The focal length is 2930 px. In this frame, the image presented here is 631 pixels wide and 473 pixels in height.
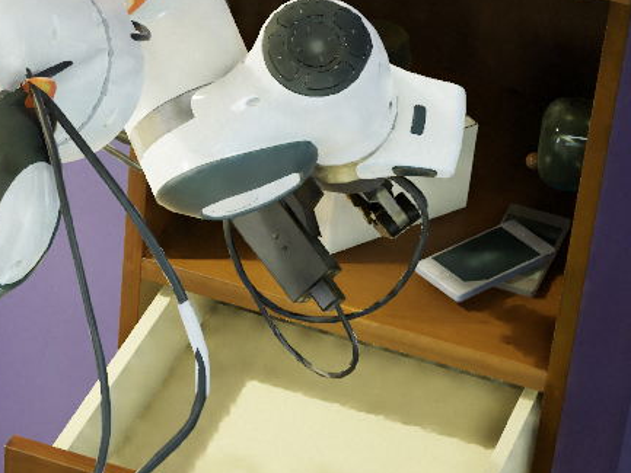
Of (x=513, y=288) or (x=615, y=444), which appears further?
(x=615, y=444)

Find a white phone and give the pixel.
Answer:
(504, 252)

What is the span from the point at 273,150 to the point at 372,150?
10.6 cm

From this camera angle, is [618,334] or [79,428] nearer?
[79,428]

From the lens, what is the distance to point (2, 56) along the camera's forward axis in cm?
160.5

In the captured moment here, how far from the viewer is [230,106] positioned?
1.891 meters

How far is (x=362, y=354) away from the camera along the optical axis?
2.434m

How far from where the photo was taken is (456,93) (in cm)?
202.0

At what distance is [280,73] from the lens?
1870 mm

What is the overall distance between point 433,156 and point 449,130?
2.2 cm

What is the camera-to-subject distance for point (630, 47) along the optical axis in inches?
82.29

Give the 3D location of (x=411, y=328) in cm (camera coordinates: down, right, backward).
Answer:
(7.1, 7.5, -227.6)

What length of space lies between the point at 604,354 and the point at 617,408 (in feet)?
0.692

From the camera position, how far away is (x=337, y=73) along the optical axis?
187.1cm

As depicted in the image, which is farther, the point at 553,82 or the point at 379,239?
the point at 553,82

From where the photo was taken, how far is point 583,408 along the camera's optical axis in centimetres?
239.1

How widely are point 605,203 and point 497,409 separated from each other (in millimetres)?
273

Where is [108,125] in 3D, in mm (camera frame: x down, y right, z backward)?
(-65, -121, -1713)
